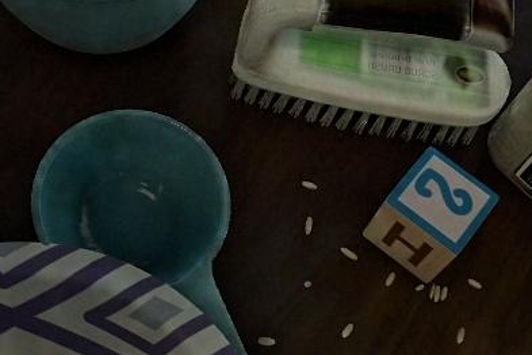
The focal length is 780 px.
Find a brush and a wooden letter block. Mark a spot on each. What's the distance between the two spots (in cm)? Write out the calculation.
Brush: pixel (359, 64), depth ≈ 29.1 cm
Wooden letter block: pixel (431, 193), depth ≈ 26.6 cm
Gap across the image ≈ 5.2 cm
Depth gap = 29.1 - 26.6 = 2.5 cm
Distance = √(gap across the image² + depth gap²) = √(5.2² + 2.5²) = 5.8 cm
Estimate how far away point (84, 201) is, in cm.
27.2
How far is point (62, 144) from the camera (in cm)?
24.8
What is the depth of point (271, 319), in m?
0.272
